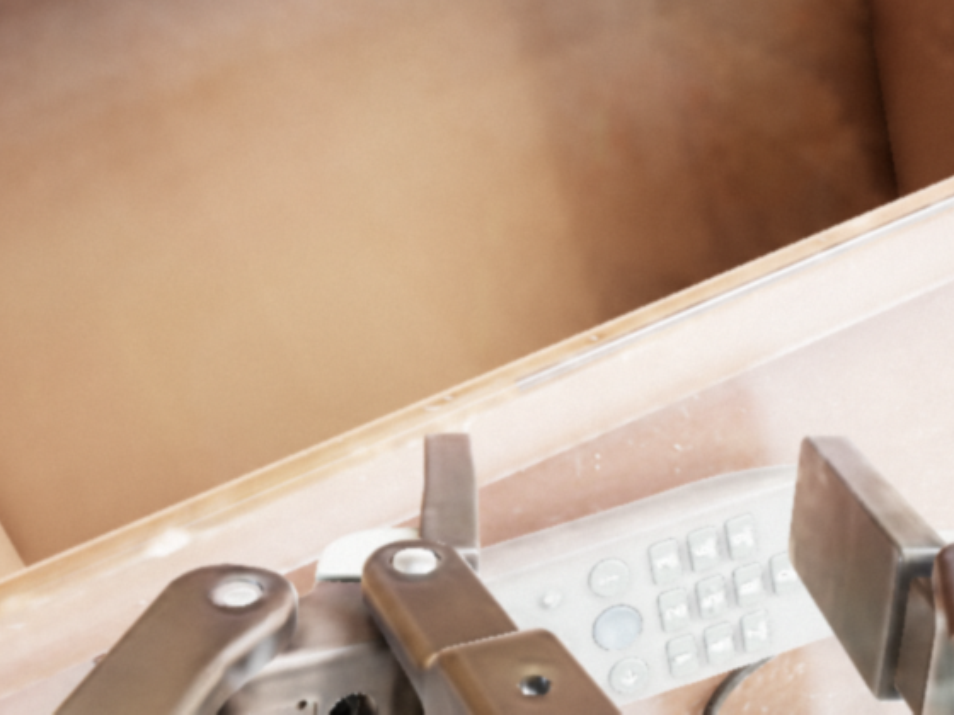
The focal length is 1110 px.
Input: you're the gripper. is the point at (820,651) less than 200 mm from your fingertips? (Y/N)
Output: Y
Input: you're the gripper. is the point at (263,365) less than 500 mm from your fingertips? (Y/N)
Output: Y
